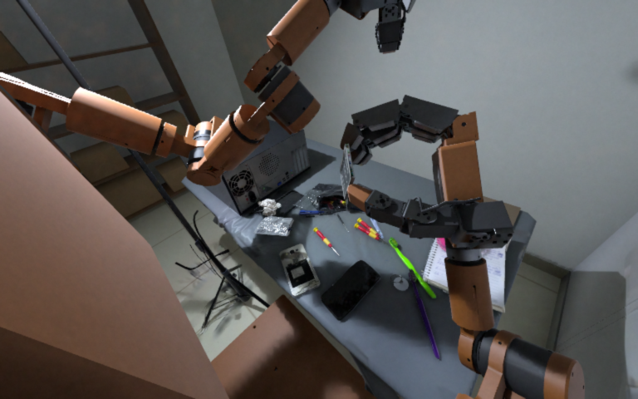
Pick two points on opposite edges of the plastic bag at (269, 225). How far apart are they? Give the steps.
Real span ~ 10.7 cm
Endpoints: (258, 224), (290, 227)
Span in the image = sqrt((290 - 258)**2 + (227 - 224)**2) = 32 px
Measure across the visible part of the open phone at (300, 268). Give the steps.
Real span ~ 7.2 cm
Endpoints: (285, 275), (311, 264)
Span in the image = sqrt((311 - 285)**2 + (275 - 264)**2) = 28 px
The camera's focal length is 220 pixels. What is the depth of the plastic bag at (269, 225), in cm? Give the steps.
Distance from the camera = focal length * real span / span in the image = 220 * 10.7 / 32 = 73.6 cm
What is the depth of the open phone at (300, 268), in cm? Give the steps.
Distance from the camera = focal length * real span / span in the image = 220 * 7.2 / 28 = 56.6 cm
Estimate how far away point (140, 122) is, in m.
0.44
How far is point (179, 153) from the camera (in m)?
0.52
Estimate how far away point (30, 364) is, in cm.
7.7
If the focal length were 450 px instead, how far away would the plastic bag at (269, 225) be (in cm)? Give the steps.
Distance from the camera = focal length * real span / span in the image = 450 * 10.7 / 32 = 150.5 cm
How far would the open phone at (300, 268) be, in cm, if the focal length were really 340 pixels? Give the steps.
Distance from the camera = focal length * real span / span in the image = 340 * 7.2 / 28 = 87.4 cm
